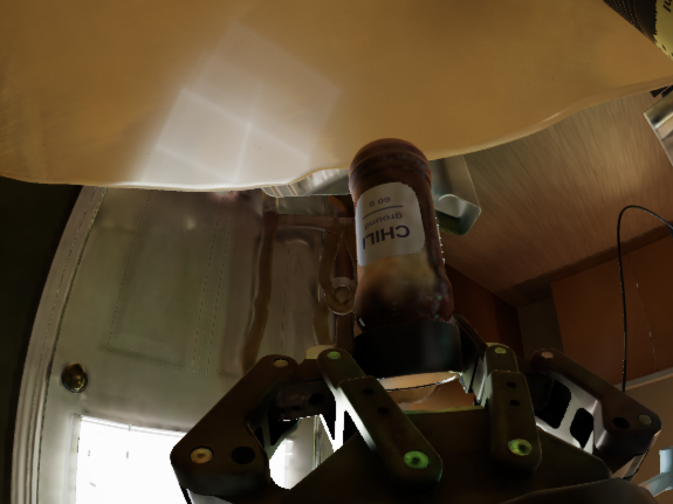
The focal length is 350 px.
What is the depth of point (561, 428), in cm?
9.6
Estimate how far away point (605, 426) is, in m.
0.069
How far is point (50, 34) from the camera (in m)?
0.162
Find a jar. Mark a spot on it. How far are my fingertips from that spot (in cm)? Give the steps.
Where the fingertips would meet: at (399, 331), depth ≈ 16.7 cm
Jar: at (398, 215), depth ≈ 15.2 cm
Ahead = object depth - fingertip depth = 15.2 - 16.7 = -1.5 cm
Right of the fingertips ≈ -0.4 cm
Down from the fingertips ≈ -5.4 cm
Total distance = √(ahead² + right² + down²) = √((-1.5)² + (-0.4)² + (-5.4)²) = 5.6 cm
